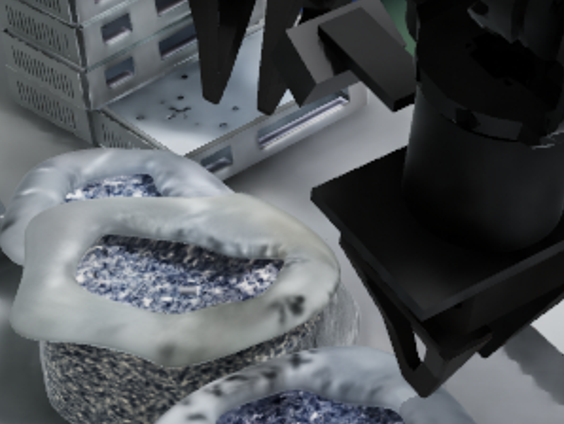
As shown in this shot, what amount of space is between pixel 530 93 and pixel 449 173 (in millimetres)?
40

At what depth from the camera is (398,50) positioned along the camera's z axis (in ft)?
2.09

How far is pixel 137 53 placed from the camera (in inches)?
39.79

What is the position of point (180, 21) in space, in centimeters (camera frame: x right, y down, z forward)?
(-6.1, -11.4, 102.5)

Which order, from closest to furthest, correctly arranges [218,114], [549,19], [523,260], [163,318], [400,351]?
[549,19] < [523,260] < [400,351] < [163,318] < [218,114]

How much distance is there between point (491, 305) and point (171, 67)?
471mm

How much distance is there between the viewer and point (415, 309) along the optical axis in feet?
1.89

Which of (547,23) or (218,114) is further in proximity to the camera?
(218,114)

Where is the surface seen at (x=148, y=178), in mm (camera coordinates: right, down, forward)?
(-74, -18, 944)

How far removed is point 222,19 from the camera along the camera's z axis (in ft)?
2.92

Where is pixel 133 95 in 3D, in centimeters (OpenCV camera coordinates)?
(-8.8, -6.9, 101.4)

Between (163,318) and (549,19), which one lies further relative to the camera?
(163,318)

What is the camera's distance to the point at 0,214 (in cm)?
92.8

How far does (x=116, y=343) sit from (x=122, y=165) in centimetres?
20.0

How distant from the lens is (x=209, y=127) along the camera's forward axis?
978 mm

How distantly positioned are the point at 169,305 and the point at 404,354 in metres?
0.17

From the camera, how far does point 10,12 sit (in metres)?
1.02

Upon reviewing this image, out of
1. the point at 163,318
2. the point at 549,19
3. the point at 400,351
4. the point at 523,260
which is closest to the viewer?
the point at 549,19

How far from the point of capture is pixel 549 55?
517mm

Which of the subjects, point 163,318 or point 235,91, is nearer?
point 163,318

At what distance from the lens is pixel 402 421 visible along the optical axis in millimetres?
734

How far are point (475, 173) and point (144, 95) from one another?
47.4cm

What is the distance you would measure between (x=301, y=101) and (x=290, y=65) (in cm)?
1.5
